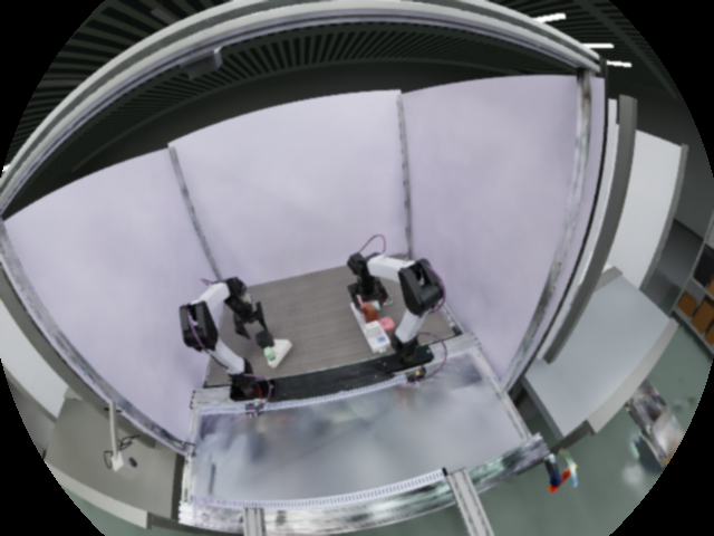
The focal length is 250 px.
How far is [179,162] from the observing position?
3.358ft

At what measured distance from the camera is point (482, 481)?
489mm

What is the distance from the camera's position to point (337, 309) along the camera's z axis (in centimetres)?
121.8

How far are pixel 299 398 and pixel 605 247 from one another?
111.2cm

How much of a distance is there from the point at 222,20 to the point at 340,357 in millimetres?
1038

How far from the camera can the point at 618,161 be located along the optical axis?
1.141 ft

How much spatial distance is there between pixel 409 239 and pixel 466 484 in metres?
1.313

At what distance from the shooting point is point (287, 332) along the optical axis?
112.7 centimetres

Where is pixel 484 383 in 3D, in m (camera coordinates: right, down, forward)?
(0.462, 0.418, 0.772)

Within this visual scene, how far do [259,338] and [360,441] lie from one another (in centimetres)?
58.3

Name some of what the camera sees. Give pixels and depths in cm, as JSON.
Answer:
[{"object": "long white power strip", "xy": [380, 342], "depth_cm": 98.1}]

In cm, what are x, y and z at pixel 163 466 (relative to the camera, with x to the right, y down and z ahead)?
(-73.3, 75.0, 54.4)

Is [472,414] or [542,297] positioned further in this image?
[472,414]

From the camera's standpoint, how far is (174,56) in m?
0.148

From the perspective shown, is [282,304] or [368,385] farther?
[282,304]

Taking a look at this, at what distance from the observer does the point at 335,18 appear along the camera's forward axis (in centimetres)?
17.8

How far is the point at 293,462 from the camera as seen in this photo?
62.3cm

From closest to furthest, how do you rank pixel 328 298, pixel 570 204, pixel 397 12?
pixel 397 12
pixel 570 204
pixel 328 298
